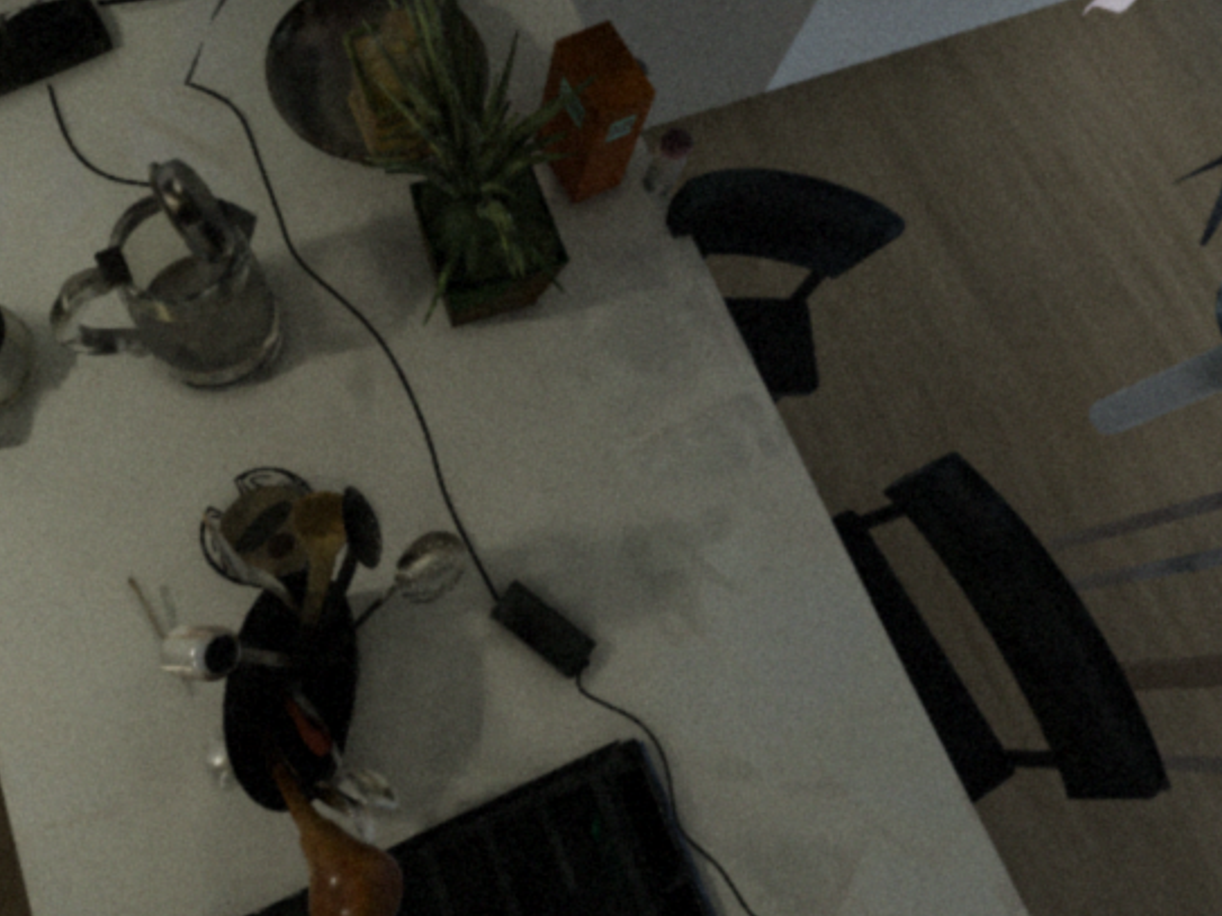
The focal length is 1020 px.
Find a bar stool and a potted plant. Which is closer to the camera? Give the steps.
Bar stool: pixel (1038, 644), depth ≈ 123.0 cm
Potted plant: pixel (489, 187), depth ≈ 105.0 cm
Comparison: 105.0 < 123.0
Closer to the camera: potted plant
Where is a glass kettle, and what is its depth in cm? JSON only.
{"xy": [185, 237], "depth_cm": 91.8}
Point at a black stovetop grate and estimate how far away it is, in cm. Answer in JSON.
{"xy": [635, 883], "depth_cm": 101.8}
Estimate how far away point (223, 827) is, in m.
1.019
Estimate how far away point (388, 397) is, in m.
1.195
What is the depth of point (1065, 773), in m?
1.242
